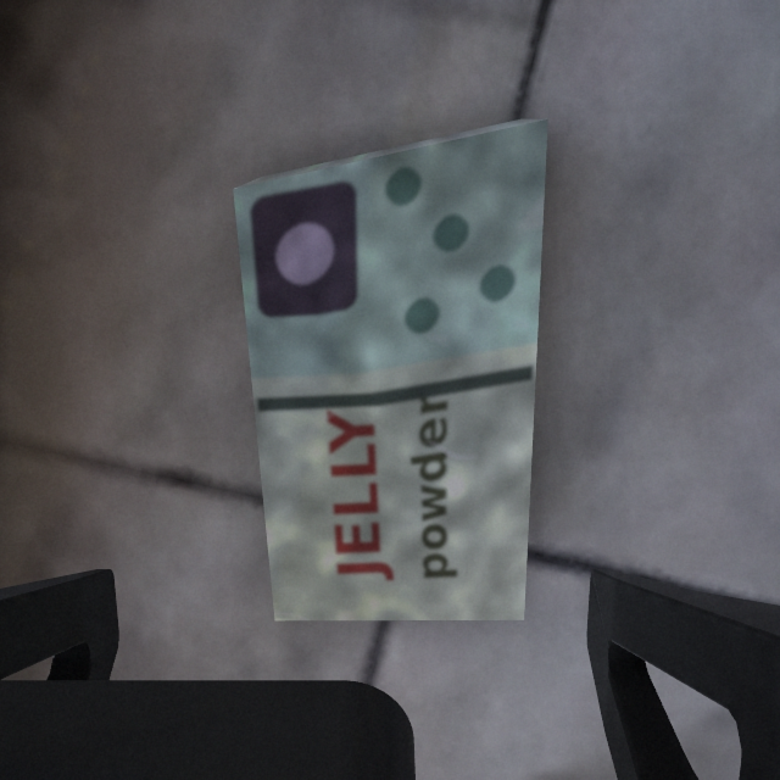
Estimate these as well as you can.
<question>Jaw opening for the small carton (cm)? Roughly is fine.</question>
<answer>Close to 6 cm.</answer>
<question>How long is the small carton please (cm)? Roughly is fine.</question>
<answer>11 cm end to end.</answer>
